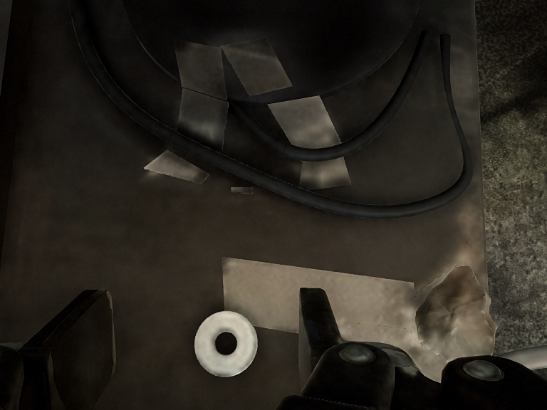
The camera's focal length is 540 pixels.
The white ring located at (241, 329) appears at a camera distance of 165 millimetres.
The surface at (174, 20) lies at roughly 186 millimetres from the camera.
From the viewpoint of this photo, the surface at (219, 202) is 178 millimetres away.
